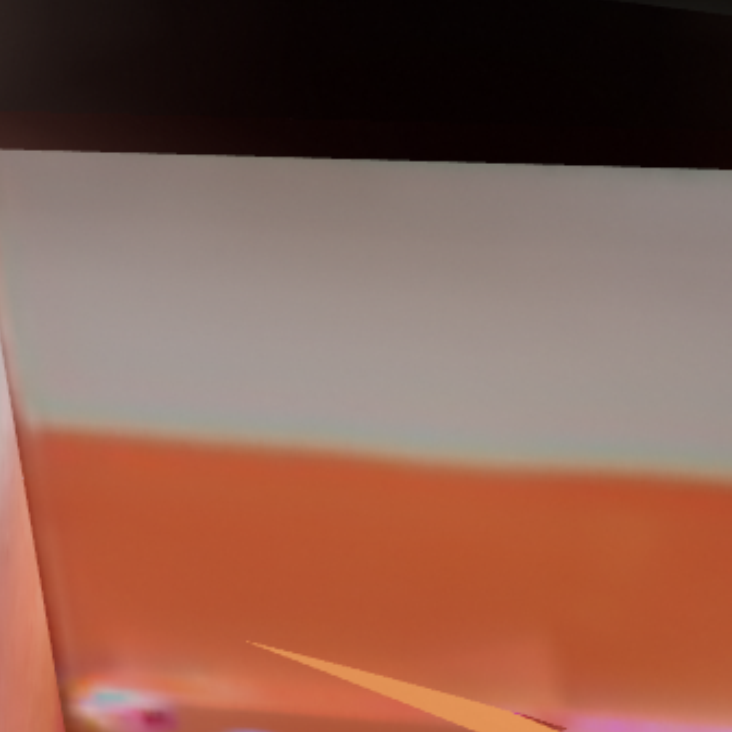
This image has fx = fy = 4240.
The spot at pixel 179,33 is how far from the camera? 0.718 metres.
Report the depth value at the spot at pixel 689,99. 0.722 metres.
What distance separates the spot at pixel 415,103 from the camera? 0.729 metres.
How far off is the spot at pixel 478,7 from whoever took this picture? 0.707 metres.
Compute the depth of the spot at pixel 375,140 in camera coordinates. 0.739 metres.
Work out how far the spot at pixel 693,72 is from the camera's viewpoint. 0.717 metres.
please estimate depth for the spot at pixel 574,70 0.719 metres.
